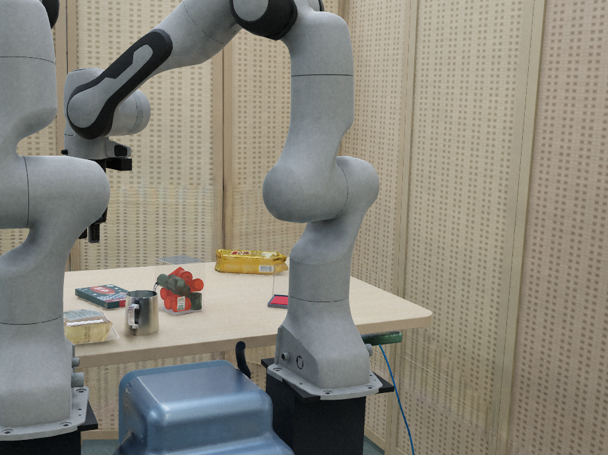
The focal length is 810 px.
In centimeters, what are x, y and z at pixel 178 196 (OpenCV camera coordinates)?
(-41.2, -10.2, 267.2)

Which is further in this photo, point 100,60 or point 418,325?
point 100,60

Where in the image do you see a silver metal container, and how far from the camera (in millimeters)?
(140,305), 1635 millimeters

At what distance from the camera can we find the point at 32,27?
1.207 metres

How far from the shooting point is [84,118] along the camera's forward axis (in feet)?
4.883

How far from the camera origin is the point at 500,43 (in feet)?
7.087

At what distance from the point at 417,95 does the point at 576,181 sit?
2.299ft

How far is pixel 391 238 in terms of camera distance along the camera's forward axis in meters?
2.678

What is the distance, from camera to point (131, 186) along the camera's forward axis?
2.648m

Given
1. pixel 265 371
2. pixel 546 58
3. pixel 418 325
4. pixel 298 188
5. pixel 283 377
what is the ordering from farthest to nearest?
1. pixel 265 371
2. pixel 546 58
3. pixel 418 325
4. pixel 283 377
5. pixel 298 188

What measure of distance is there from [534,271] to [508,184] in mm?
245

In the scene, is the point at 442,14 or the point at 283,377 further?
the point at 442,14

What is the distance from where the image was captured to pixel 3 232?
2.591 meters

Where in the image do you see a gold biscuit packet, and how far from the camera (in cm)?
[240, 257], 221.6 cm

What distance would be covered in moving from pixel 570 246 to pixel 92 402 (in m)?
1.667

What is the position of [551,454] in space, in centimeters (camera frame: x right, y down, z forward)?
(62.7, 57.6, 205.0)

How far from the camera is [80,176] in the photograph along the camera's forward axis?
1230 mm

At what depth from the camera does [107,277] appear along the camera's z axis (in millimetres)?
2129

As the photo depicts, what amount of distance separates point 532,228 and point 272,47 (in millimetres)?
1140
